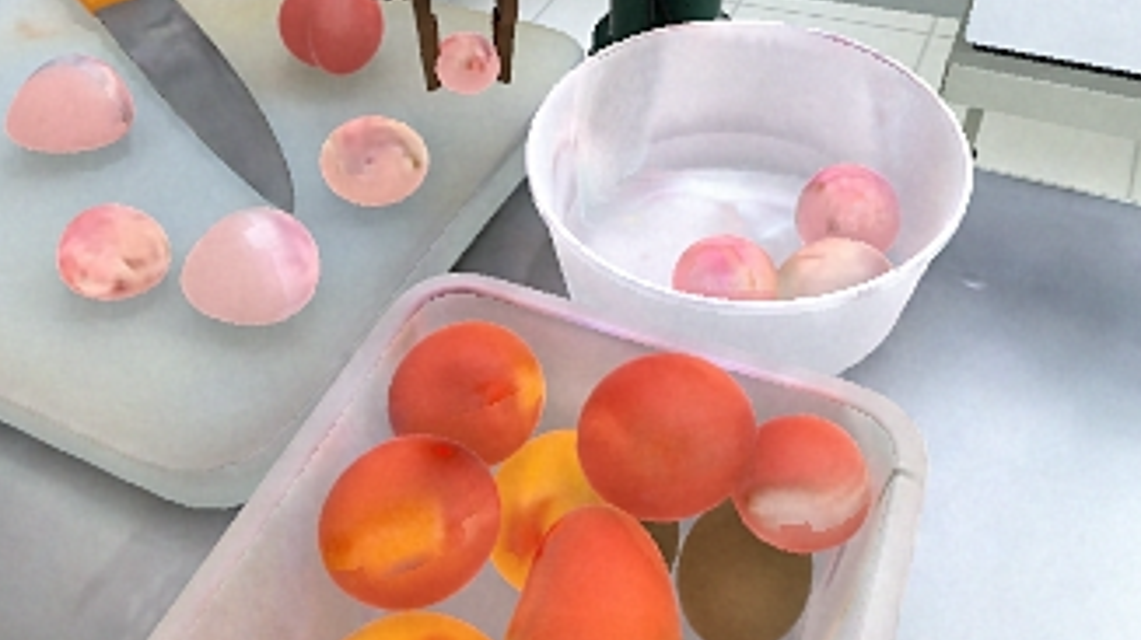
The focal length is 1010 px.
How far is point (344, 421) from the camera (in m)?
0.341
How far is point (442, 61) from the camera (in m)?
0.478
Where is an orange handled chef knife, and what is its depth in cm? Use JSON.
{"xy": [169, 29], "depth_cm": 60.4}
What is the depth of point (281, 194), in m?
0.503
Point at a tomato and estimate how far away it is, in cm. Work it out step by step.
Position in the image: (810, 480)
Endpoints: (783, 548), (829, 423)
Size in the image = sqrt((829 - 783)^2 + (548 - 423)^2) = 133 px
True size: about 4.2 cm
Distance from the camera = focal length * true size / size in the image = 1010 * 4.2 / 133 = 31.9 cm
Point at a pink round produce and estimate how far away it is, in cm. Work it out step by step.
Position in the image: (64, 85)
Endpoints: (55, 60), (77, 150)
Size in the image = sqrt((77 - 55)^2 + (150 - 60)^2) = 93 px
True size: about 4.5 cm
Distance from the camera = focal length * true size / size in the image = 1010 * 4.5 / 93 = 48.9 cm
